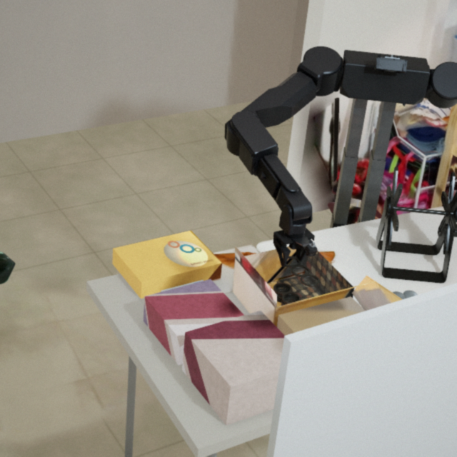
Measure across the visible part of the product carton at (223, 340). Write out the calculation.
Physical span ≈ 26.0 cm
Opposite edges: (184, 372), (261, 311)
Apparent span = √((261 - 184)² + (372 - 311)²) = 98 px
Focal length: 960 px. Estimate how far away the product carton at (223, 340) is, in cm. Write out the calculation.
Depth = focal length · physical span / apparent span = 960 · 26.0 / 98 = 254.7 cm
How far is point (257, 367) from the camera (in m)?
2.360
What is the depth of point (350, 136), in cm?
321.2
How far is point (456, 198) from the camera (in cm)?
287.7
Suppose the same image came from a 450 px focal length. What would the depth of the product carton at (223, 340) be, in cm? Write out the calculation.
Depth = focal length · physical span / apparent span = 450 · 26.0 / 98 = 119.4 cm
